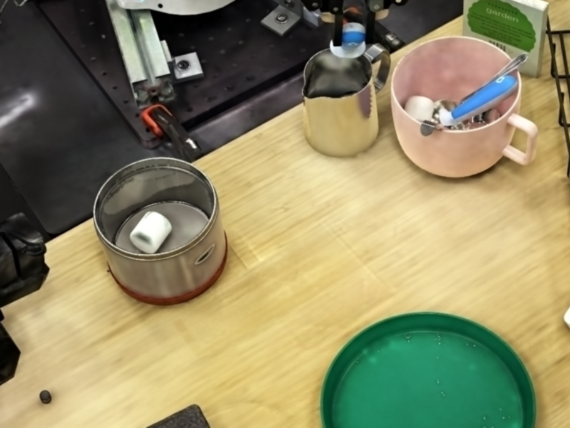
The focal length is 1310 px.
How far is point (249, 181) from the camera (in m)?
1.321
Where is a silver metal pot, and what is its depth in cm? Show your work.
Pixel: (152, 186)
Edges: (139, 160), (186, 301)
Size in pixels = sqrt((186 - 139)^2 + (301 - 160)^2) = 149 px
Real size: about 14.0 cm
Depth = focal length * real size / size in pixels = 1310 * 14.0 / 149 = 123.1 cm
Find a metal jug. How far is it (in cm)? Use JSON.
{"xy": [353, 118], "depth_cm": 129.4}
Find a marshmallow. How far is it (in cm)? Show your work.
Pixel: (152, 234)
Edges: (138, 248), (163, 215)
Size in pixels = sqrt((163 - 138)^2 + (248 - 215)^2) = 41 px
Real size: about 3.9 cm
Depth = focal length * real size / size in pixels = 1310 * 3.9 / 41 = 124.6 cm
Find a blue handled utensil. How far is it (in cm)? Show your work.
Pixel: (480, 101)
Edges: (440, 122), (517, 81)
Size in pixels = sqrt((517 - 440)^2 + (122 - 81)^2) = 87 px
Real size: about 8.5 cm
Depth = focal length * real size / size in pixels = 1310 * 8.5 / 87 = 128.0 cm
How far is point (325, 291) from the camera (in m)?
1.235
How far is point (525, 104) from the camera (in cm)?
136.3
